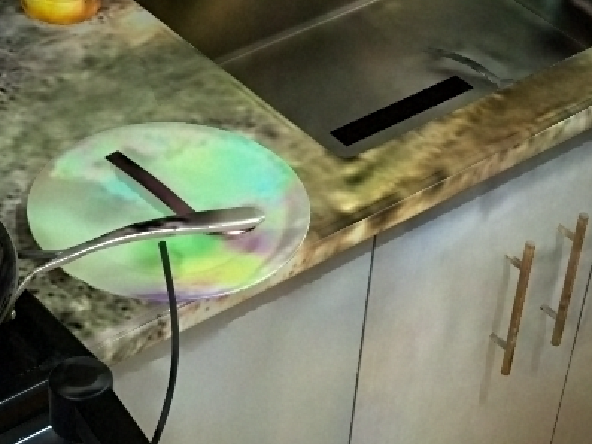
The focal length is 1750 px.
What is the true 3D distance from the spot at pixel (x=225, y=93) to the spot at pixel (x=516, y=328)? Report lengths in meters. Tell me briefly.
Around 0.47 m, point to point.

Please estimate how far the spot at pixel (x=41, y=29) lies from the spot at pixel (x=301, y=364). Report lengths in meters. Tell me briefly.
About 0.48 m, straight-line.

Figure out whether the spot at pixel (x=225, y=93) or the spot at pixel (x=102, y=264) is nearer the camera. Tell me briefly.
The spot at pixel (x=102, y=264) is closer to the camera.

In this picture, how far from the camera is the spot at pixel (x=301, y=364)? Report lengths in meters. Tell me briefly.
About 1.88 m.

